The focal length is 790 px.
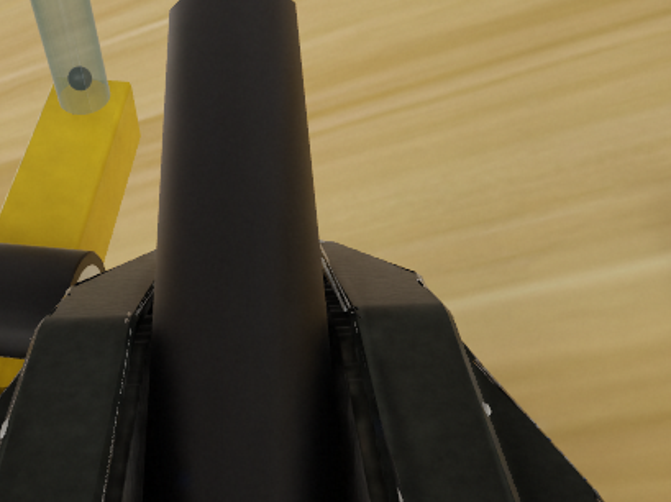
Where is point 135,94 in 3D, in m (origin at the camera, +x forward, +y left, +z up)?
(0.383, 0.099, 0.077)

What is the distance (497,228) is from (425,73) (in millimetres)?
86

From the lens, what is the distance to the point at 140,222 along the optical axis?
1.087 feet

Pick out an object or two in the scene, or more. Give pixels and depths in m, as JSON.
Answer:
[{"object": "handle", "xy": [250, 499], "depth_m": 0.047}]

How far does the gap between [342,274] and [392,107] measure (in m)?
0.265

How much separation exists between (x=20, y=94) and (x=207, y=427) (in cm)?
41.0

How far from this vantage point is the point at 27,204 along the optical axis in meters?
0.115

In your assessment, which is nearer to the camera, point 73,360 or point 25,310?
point 73,360

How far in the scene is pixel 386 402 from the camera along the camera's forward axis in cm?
5.1

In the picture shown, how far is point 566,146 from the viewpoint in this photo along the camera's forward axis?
0.292m

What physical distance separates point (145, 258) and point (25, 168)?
0.050 metres

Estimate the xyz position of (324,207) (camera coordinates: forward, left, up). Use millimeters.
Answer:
(308, 5, 17)

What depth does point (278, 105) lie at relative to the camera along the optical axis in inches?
2.69

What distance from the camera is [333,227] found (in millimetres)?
301

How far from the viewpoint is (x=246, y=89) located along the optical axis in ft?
0.222

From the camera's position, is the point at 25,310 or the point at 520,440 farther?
the point at 25,310

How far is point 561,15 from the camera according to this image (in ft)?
1.082
